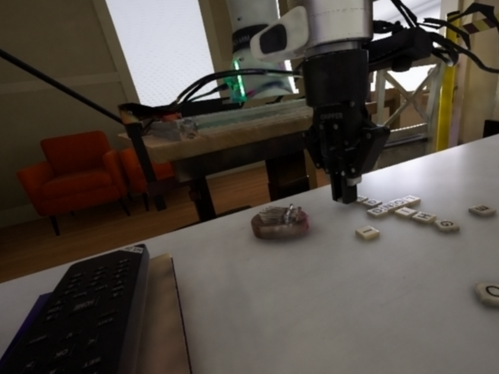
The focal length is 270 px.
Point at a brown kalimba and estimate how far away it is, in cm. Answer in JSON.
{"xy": [279, 221], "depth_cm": 31.4}
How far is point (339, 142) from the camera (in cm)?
31.7
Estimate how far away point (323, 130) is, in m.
0.332
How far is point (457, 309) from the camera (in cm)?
18.5
